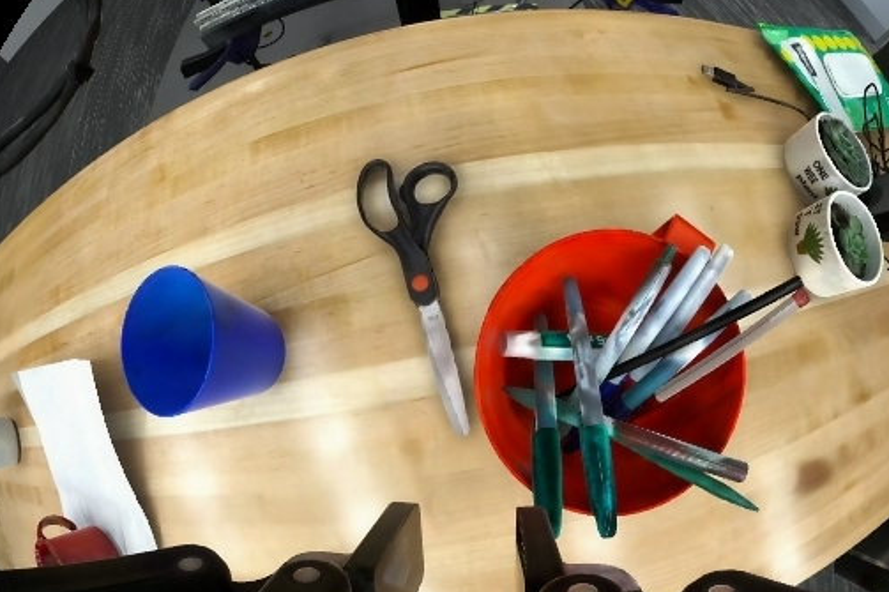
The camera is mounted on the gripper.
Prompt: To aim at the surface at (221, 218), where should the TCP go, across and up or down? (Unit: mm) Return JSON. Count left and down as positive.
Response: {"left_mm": 220, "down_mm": -157}

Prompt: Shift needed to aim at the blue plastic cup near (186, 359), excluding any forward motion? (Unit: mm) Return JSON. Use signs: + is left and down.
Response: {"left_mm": 204, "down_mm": -41}

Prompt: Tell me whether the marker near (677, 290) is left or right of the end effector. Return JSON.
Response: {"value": "right"}

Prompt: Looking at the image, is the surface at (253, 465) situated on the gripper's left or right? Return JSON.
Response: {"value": "left"}

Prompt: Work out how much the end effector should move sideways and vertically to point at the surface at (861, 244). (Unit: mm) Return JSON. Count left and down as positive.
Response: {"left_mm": -311, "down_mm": -133}

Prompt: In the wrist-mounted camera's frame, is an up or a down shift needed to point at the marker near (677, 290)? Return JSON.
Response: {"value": "up"}

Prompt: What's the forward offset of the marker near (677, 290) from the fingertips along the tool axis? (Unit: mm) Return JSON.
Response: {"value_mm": 86}

